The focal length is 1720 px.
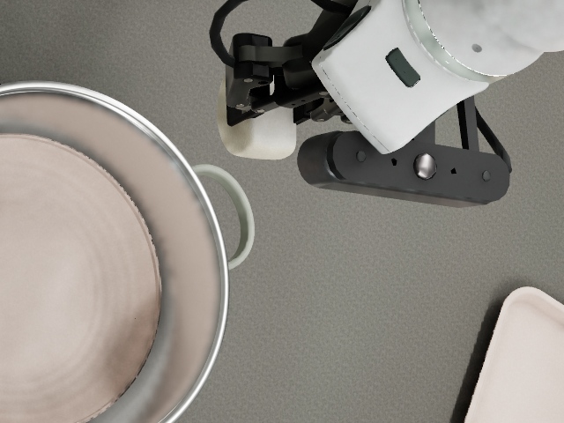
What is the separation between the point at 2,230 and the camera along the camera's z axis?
1.16 m

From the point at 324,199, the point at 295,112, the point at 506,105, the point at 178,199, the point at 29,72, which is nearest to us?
the point at 295,112

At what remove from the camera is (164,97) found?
51.15 inches

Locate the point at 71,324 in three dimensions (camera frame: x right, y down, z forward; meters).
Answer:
(-0.143, 0.077, 1.168)

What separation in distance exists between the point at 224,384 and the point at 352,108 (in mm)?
438

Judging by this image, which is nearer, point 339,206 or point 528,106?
point 339,206

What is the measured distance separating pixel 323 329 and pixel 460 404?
14.0cm

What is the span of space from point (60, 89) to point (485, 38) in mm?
337

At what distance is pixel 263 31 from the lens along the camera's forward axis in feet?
4.46

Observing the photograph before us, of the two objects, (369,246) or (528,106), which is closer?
(369,246)

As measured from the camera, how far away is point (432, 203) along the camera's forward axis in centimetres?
96.6

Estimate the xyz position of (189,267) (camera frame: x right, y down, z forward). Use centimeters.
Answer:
(-6.3, 3.8, 115.9)

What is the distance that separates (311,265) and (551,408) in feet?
0.83

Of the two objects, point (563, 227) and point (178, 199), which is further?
point (563, 227)

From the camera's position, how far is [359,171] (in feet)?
2.98

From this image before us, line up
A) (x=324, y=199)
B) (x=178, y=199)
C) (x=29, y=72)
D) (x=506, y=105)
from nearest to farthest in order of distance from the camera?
(x=178, y=199), (x=29, y=72), (x=324, y=199), (x=506, y=105)

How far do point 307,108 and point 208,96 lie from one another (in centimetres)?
26.1

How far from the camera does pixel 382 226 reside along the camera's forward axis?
1.38m

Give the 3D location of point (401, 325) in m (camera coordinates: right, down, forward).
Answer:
(0.095, 0.091, 1.372)

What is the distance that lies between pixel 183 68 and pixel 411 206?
0.742ft

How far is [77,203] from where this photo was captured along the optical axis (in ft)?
3.88

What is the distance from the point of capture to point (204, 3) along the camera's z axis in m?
1.33

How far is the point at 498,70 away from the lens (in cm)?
88.8
